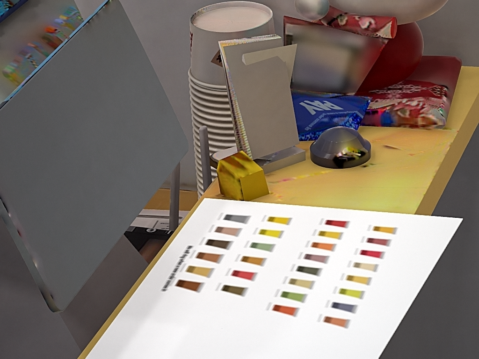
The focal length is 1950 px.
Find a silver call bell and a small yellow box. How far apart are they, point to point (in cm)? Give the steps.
Silver call bell: at (333, 151), depth ≈ 226.0 cm
Small yellow box: at (233, 181), depth ≈ 218.9 cm
Gap in the image plane ≈ 12.1 cm
Depth gap = 226.0 - 218.9 = 7.1 cm
Total distance = √(gap in the image plane² + depth gap²) = √(12.1² + 7.1²) = 14.0 cm
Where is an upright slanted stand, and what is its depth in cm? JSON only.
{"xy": [255, 60], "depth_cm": 223.4}
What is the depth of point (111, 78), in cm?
199.0
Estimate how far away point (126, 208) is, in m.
1.94
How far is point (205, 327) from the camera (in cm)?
193.2
